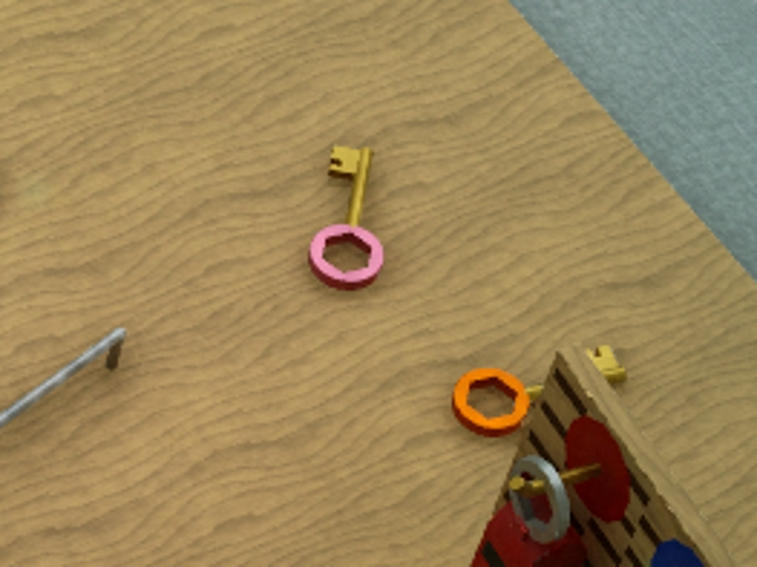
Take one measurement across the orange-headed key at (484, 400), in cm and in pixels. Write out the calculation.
Real span ~ 2.2 cm
Endpoints: (454, 390), (526, 414)
Span in pixels = sqrt((526 - 454)**2 + (414 - 390)**2) = 76 px
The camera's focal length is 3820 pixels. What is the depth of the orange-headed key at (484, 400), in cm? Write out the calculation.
Distance = focal length * real span / span in pixels = 3820 * 2.2 / 76 = 110.6 cm
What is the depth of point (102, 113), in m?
1.154
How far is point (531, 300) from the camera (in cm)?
112.7
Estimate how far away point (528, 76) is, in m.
1.180
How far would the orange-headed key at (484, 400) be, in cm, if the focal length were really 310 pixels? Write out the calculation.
Distance = focal length * real span / span in pixels = 310 * 2.2 / 76 = 9.0 cm
